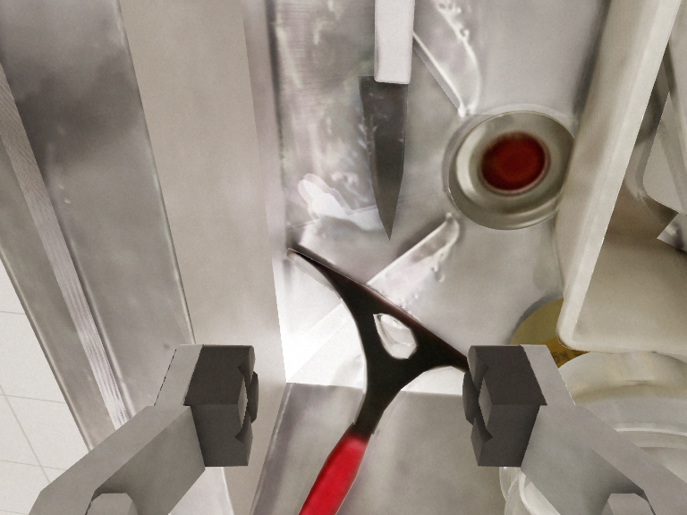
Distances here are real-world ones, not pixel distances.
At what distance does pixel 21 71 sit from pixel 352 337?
39.2 centimetres

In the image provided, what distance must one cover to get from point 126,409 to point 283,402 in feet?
0.752

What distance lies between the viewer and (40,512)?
72 millimetres

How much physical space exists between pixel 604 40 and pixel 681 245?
0.658 feet

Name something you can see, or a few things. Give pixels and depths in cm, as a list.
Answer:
- kitchen knife (383,122): 40.9 cm

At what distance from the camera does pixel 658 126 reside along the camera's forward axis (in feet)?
1.232

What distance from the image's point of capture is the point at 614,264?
0.433 meters

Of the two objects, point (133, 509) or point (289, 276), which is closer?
point (133, 509)

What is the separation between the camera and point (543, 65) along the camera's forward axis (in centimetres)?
39.2

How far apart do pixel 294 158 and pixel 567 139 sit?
8.81 inches

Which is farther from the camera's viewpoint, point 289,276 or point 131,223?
point 289,276

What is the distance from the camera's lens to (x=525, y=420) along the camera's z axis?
9.2cm

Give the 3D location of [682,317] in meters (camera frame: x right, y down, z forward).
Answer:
(0.259, 0.046, 0.396)

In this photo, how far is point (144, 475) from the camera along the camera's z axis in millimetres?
83

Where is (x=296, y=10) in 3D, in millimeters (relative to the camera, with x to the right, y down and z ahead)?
(-34, -178, 374)

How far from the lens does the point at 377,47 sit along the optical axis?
1.212 ft

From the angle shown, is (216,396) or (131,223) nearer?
(216,396)

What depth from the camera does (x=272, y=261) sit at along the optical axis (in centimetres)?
49.2
